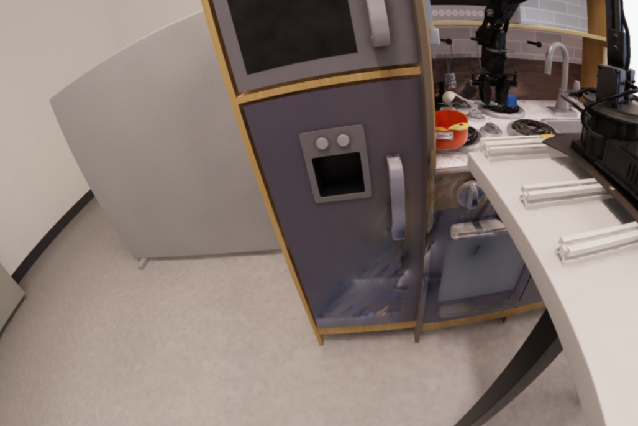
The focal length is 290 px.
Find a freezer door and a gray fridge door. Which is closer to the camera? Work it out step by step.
Freezer door: pixel (356, 19), depth ≈ 35.1 cm
Gray fridge door: pixel (332, 176), depth ≈ 56.7 cm
Comparison: 35.1 < 56.7
Closer: freezer door
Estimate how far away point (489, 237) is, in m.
0.563
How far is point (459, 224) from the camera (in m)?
0.531
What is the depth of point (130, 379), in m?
0.841
